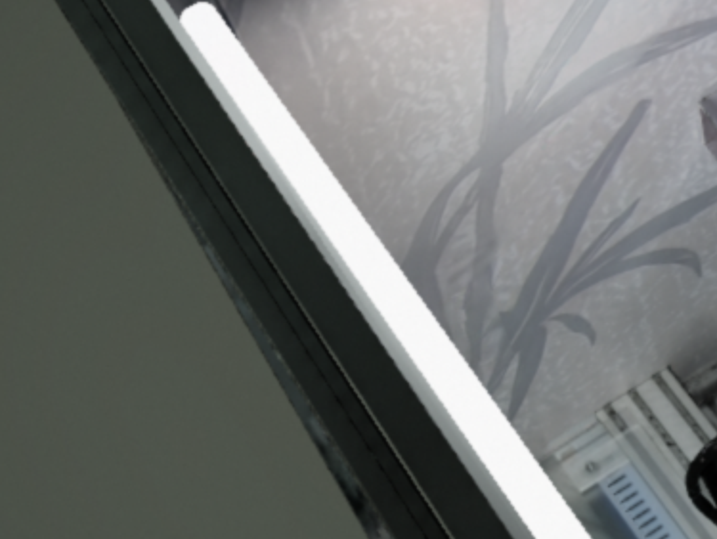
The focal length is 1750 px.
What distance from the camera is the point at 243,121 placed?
0.862m

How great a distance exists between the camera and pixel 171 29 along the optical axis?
0.905 meters

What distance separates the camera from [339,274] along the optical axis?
2.630 ft

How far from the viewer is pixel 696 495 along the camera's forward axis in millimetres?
1302

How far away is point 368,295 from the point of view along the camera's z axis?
792 mm

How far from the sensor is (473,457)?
2.417 feet

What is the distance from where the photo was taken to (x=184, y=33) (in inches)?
35.51

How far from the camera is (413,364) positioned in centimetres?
76.8
